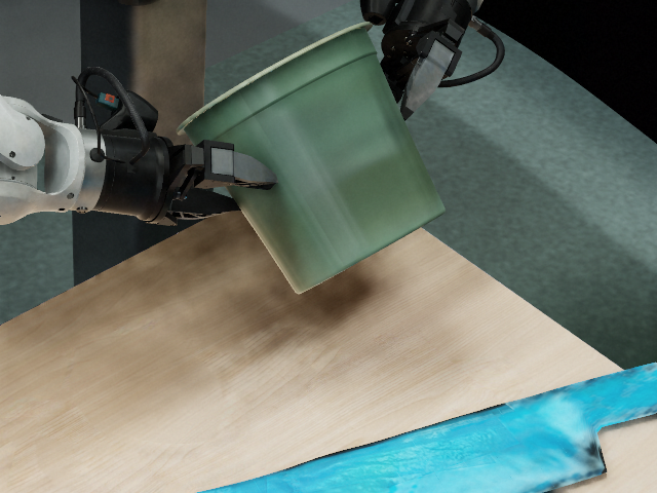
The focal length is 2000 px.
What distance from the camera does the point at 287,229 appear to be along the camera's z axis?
6.199 ft

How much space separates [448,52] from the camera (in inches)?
77.99

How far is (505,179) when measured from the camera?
10.546 ft

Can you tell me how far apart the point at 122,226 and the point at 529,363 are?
0.47 metres

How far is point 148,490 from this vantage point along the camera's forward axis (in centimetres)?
184.2

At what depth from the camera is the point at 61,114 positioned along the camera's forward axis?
328.1cm

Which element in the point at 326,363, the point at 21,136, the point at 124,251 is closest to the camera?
the point at 21,136

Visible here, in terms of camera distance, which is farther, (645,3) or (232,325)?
(645,3)

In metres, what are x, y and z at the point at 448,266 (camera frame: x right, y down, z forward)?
(0.126, 0.021, 2.110)

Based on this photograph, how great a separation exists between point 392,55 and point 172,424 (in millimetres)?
452

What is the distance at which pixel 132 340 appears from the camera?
199.5cm

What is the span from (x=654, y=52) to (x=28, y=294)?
0.99 m

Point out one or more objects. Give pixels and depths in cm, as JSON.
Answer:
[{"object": "green waste bin", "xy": [349, 201], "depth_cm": 186.7}]

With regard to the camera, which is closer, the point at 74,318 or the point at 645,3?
the point at 74,318

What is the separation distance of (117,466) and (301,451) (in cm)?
17.3

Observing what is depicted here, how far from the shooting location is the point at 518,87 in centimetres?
341.2

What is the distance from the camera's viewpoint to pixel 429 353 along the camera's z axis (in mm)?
2005

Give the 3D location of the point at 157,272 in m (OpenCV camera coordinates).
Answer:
(-0.177, 0.027, 2.076)
